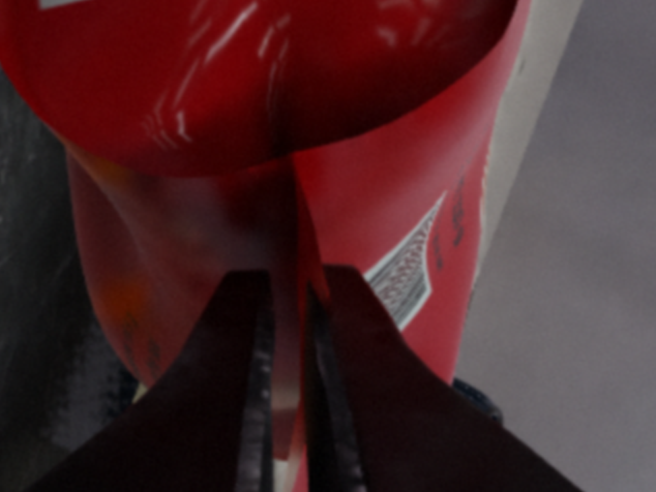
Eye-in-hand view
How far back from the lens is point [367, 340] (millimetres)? Depth: 164 mm.
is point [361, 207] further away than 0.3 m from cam Nope
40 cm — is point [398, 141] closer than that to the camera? Yep
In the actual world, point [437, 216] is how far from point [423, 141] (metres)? About 0.053 m, straight-line.
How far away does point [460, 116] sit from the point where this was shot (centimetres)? Looks like 18.0 cm.
